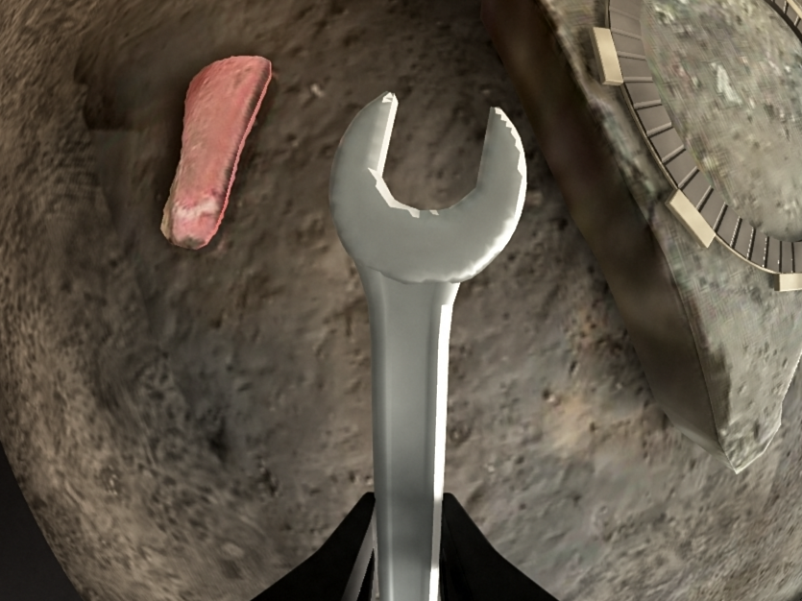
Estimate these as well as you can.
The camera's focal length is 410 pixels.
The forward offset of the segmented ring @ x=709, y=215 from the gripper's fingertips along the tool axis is 0.7 cm.
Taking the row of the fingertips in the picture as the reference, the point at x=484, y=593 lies below it.
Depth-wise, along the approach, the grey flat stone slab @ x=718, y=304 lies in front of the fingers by 0.5 cm.
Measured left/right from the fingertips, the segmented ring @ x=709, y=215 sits 7.5 cm to the right.
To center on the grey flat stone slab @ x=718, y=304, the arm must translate right.
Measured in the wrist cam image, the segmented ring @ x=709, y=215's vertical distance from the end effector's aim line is 7.8 cm up.
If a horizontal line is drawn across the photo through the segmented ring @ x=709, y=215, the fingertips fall below it.
